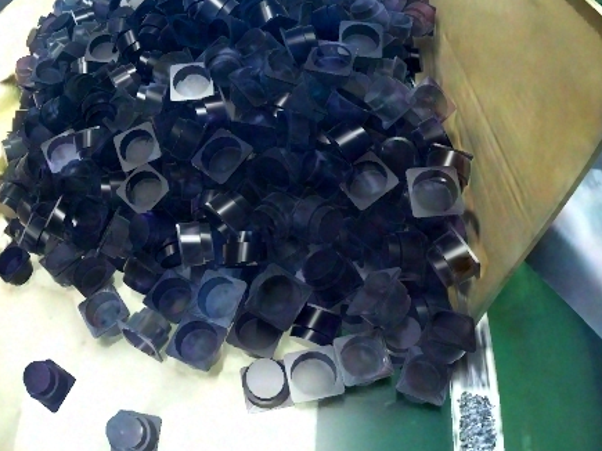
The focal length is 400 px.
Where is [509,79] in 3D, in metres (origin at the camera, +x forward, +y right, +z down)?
(0.244, 0.146, -0.103)

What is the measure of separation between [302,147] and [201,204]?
0.108 m

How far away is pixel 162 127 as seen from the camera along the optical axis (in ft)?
1.242

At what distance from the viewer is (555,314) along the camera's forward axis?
0.415 m

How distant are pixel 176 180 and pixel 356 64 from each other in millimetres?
210

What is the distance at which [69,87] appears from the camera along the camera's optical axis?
40.1cm

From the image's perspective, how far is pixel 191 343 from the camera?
33.9cm

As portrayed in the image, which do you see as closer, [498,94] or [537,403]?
[498,94]

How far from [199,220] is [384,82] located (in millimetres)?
217

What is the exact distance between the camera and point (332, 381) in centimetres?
32.1

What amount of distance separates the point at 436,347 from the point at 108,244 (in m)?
0.308

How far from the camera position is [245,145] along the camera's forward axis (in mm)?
344

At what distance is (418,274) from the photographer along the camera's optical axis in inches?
12.33

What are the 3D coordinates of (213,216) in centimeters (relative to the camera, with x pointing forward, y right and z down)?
(36.9, -8.1, -0.9)

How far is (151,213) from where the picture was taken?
36.2cm

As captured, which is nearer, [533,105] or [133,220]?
[533,105]

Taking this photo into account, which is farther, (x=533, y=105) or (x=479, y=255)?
(x=479, y=255)

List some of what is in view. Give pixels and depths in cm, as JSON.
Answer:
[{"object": "dark flanged cylinder", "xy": [51, 383], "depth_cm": 29.4}]
